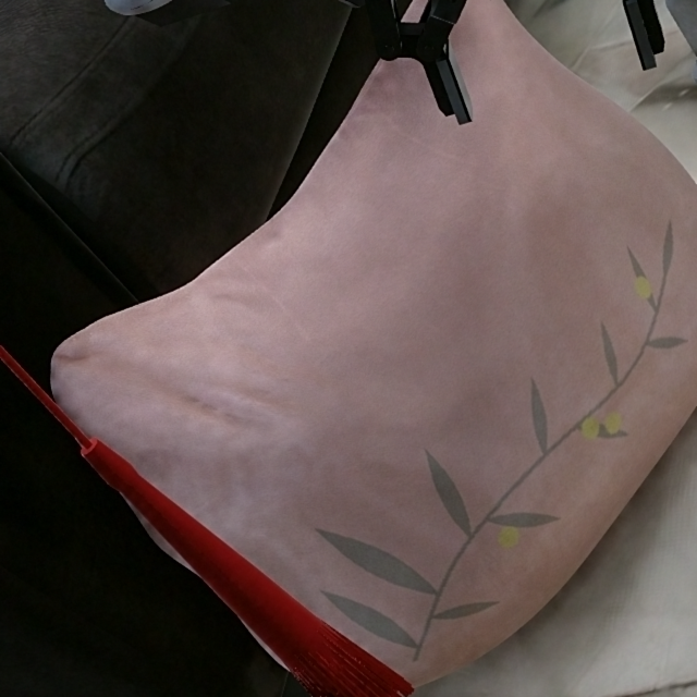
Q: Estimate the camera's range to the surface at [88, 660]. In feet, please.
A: 4.2 feet.
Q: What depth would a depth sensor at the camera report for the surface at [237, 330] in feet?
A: Roughly 4.2 feet.
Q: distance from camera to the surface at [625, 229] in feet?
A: Approximately 4.4 feet.
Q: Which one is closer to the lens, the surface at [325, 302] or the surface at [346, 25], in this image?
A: I'd say the surface at [325, 302].
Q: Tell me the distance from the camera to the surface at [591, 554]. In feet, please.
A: Roughly 4.6 feet from the viewpoint.
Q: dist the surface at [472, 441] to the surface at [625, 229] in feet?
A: Approximately 0.6 feet.
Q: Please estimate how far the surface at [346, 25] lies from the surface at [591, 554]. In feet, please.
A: 1.7 feet
